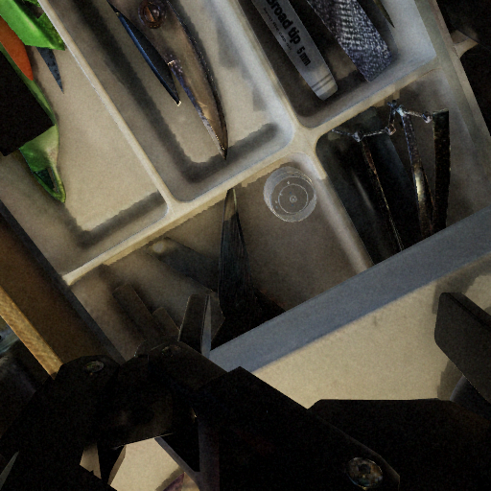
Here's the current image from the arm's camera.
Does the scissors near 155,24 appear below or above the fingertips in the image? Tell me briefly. The scissors near 155,24 appears above the fingertips in the image.
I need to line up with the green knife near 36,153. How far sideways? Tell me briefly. 171mm left or so.
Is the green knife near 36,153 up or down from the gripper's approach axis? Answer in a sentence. Move up.
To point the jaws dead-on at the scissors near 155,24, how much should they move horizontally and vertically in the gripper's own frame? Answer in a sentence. Move the gripper 81mm left and 128mm up.
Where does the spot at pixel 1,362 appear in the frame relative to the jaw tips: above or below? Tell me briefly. In the frame, the spot at pixel 1,362 is below the jaw tips.
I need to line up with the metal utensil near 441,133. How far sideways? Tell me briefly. 87mm right or so.
